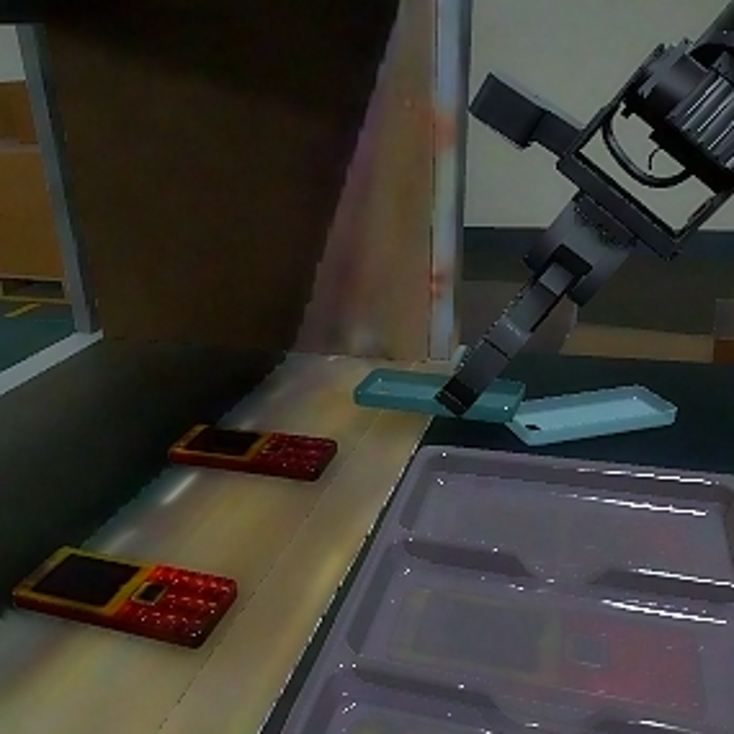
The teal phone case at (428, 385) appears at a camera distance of 0.705 metres.
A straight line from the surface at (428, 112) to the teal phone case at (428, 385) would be 0.250 metres long.
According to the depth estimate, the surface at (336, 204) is 0.803 metres from the camera.
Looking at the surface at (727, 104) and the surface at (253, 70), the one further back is the surface at (253, 70).
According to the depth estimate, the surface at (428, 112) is 0.748 metres from the camera.
